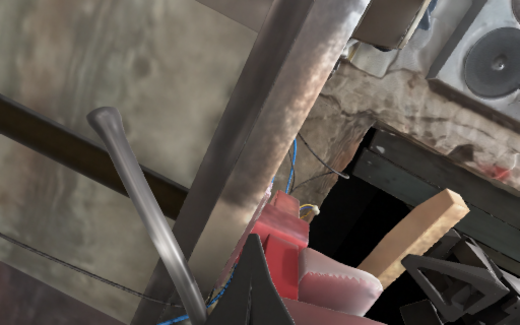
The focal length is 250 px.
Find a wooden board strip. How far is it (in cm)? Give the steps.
Location: (405, 235)
Endpoints: (399, 222), (426, 251)
Span in the image = √((426 - 399)² + (251 - 222)²) = 40 px
Actual span ≈ 4.3 cm
Depth = focal length × actual span / span in the image = 250 × 4.3 / 40 = 26.9 cm
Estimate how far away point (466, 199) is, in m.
0.577
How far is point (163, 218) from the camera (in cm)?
9.7
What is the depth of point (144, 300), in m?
0.260
